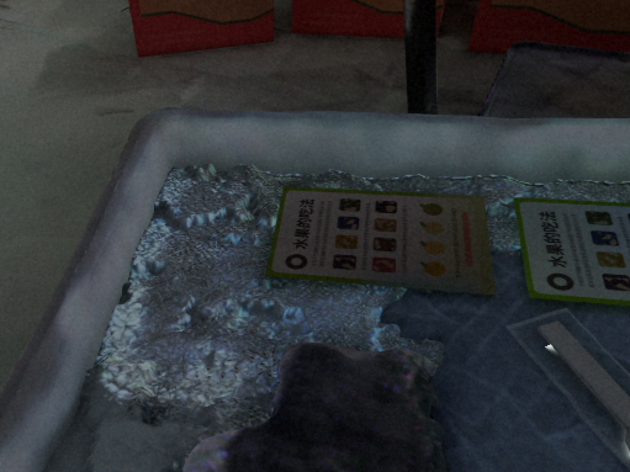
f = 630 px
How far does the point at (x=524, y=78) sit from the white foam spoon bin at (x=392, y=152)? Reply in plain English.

It's about 514 mm.

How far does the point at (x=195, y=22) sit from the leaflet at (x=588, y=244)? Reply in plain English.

It's about 927 mm.

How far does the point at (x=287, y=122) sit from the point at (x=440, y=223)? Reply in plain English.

It's about 126 mm.

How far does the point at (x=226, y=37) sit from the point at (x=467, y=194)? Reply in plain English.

It's about 854 mm.

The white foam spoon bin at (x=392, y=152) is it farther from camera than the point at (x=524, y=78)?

no

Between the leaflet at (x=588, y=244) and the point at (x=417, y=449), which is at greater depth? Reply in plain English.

The farther one is the leaflet at (x=588, y=244).

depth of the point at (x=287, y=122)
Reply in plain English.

460 mm.

